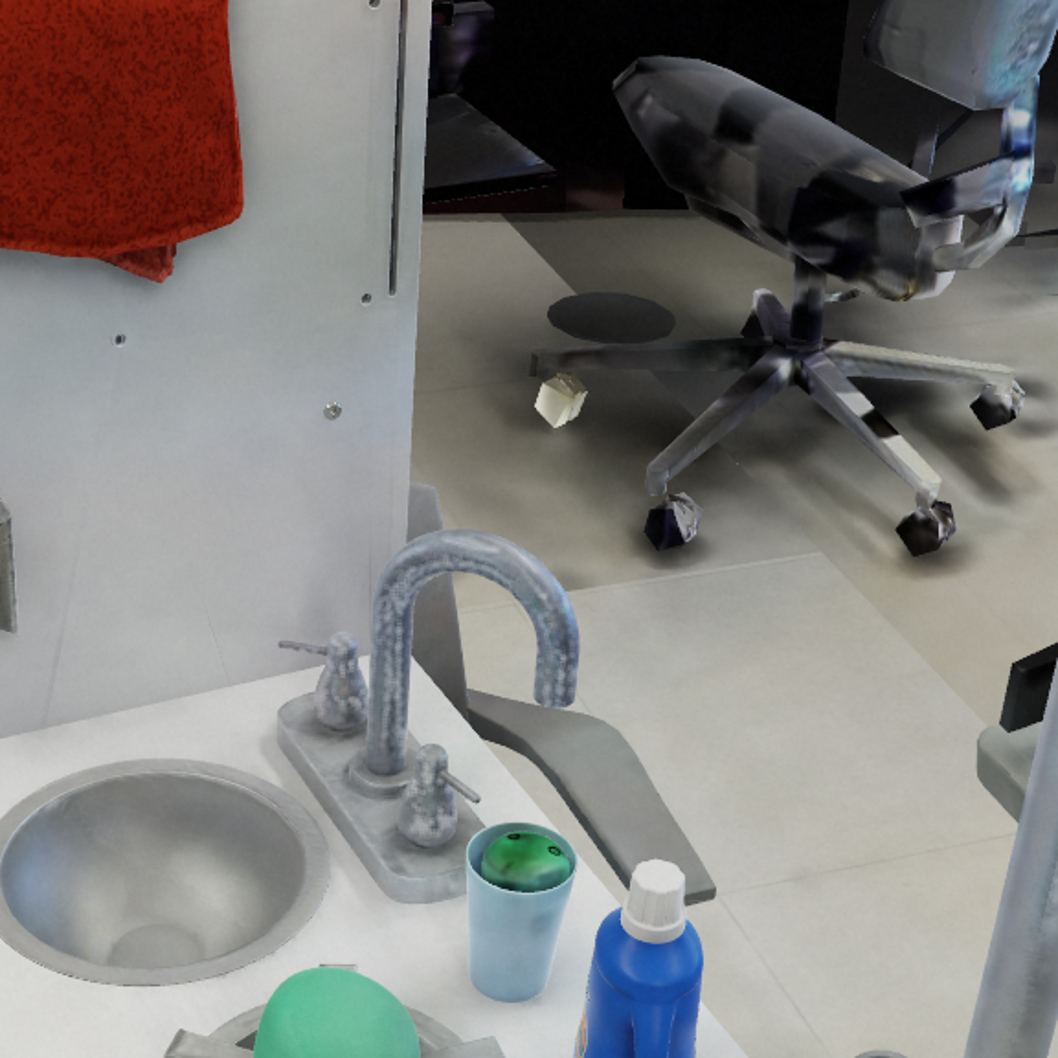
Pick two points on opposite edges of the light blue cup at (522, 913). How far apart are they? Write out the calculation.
True size ≈ 7.8 cm
Edge pixels: (522, 821), (522, 1001)
Size in the image = 1001 - 821 = 180 px
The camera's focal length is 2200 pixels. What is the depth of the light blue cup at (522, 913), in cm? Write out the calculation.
Depth = focal length * true size / size in the image = 2200 * 7.8 / 180 = 95.3 cm
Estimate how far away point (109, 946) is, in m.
1.061
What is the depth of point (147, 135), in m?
0.957
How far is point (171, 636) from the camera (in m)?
1.130
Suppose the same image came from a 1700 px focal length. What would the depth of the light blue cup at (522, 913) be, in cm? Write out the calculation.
Depth = focal length * true size / size in the image = 1700 * 7.8 / 180 = 73.7 cm
